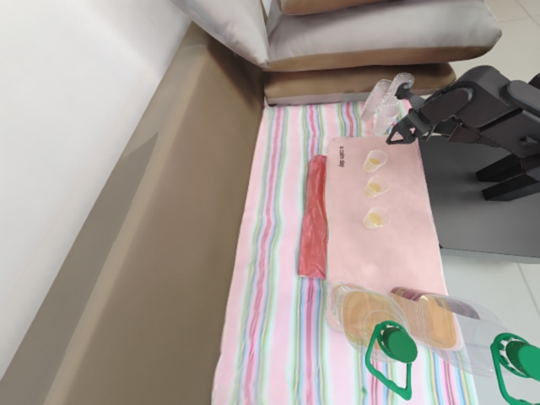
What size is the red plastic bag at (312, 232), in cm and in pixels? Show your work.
Actual span ~ 47.6 cm
Endpoints: (311, 277), (316, 154)
Span in pixels = sqrt((316 - 311)**2 + (277 - 154)**2) = 123 px
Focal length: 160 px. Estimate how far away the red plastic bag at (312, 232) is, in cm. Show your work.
Depth = focal length * actual span / span in pixels = 160 * 47.6 / 123 = 61.9 cm
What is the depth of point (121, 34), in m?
0.46
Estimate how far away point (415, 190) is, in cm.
58.9
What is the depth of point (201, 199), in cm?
48.3
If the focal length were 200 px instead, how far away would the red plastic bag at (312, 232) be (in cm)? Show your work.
Depth = focal length * actual span / span in pixels = 200 * 47.6 / 123 = 77.4 cm
